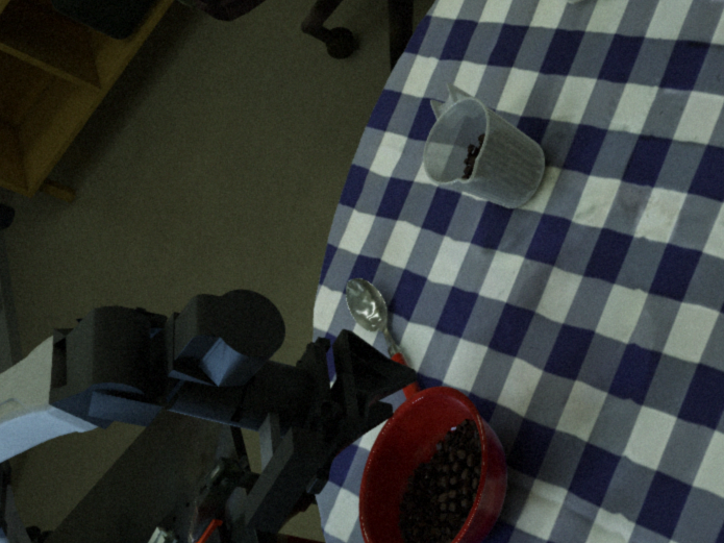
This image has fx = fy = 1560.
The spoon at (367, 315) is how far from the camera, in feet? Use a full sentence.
The spoon at (367, 315) lies at roughly 5 ft from the camera.

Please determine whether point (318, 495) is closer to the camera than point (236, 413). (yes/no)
No.

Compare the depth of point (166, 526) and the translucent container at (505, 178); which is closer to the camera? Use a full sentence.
Looking at point (166, 526) and the translucent container at (505, 178), what sits nearer the lens is the translucent container at (505, 178).

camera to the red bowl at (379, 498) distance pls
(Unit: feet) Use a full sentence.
Seen from the camera, the red bowl at (379, 498) lies at a depth of 5 ft.

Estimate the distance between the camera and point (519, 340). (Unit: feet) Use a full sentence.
The distance from the camera to point (519, 340) comes out to 5 ft.

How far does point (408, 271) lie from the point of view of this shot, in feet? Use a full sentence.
Point (408, 271) lies at roughly 5 ft from the camera.

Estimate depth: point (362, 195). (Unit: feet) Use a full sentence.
The z-distance from the camera to point (362, 195) is 5 ft.

